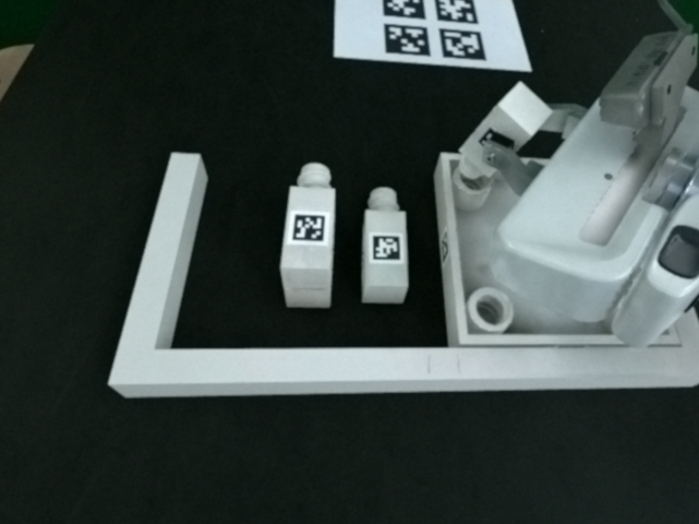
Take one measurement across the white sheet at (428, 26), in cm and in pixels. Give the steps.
Real size ≈ 21.1 cm
Opposite edges: (335, 19), (521, 33)
Size in the image = √((521 − 335)² + (33 − 19)²) = 187 px
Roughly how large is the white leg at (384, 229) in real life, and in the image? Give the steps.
Real size ≈ 8.9 cm
Opposite edges: (384, 188), (384, 302)
Size in the image = 302 − 188 = 114 px
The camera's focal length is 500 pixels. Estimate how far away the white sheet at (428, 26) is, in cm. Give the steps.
Distance = focal length × real size ÷ size in the image = 500 × 21.1 ÷ 187 = 56.4 cm
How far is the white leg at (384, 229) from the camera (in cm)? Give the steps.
Distance = focal length × real size ÷ size in the image = 500 × 8.9 ÷ 114 = 39.0 cm
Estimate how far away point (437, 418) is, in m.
0.334
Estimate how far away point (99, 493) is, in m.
0.283
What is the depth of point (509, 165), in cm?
32.2
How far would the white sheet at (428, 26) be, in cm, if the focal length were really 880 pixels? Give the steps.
Distance = focal length × real size ÷ size in the image = 880 × 21.1 ÷ 187 = 99.3 cm
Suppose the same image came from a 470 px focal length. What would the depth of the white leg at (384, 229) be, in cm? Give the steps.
Distance = focal length × real size ÷ size in the image = 470 × 8.9 ÷ 114 = 36.7 cm
